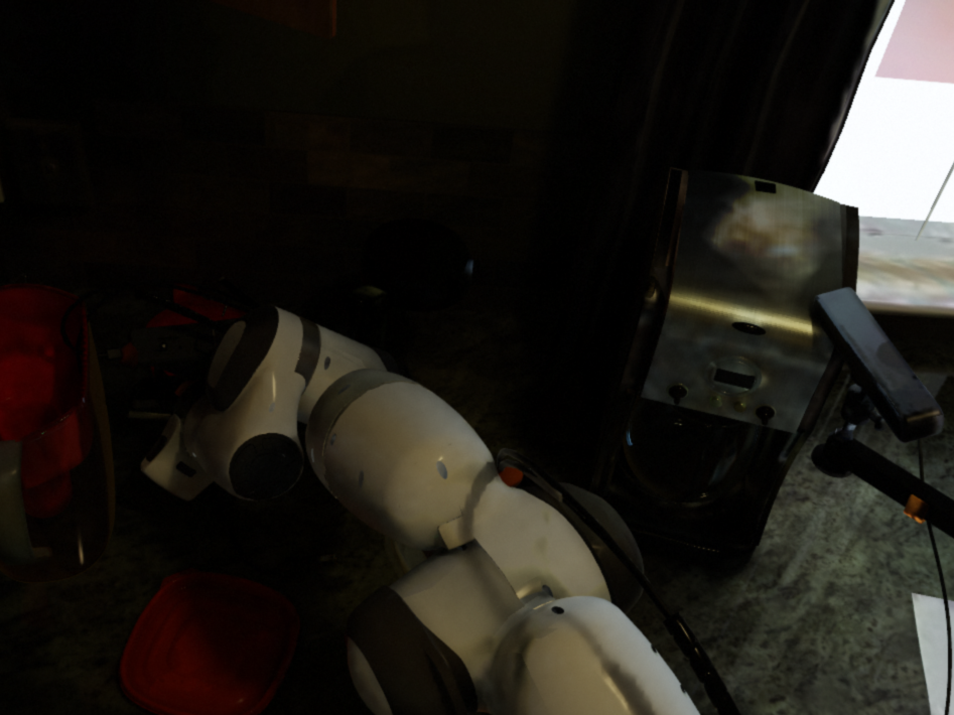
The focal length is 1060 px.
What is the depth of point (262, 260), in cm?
137.6
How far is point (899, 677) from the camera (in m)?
1.110
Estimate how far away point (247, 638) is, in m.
1.052
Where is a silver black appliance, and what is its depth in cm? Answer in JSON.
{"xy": [691, 341], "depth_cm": 98.6}
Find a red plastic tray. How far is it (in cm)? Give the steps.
Location: (195, 626)
Endpoints: (136, 622), (284, 676)
Size in the image = √((284 − 136)² + (676 − 622)²) = 158 px
Real size ≈ 15.8 cm
Depth = focal length × real size ÷ size in the image = 1060 × 15.8 ÷ 158 = 106.0 cm
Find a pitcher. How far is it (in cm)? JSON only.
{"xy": [10, 467], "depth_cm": 89.6}
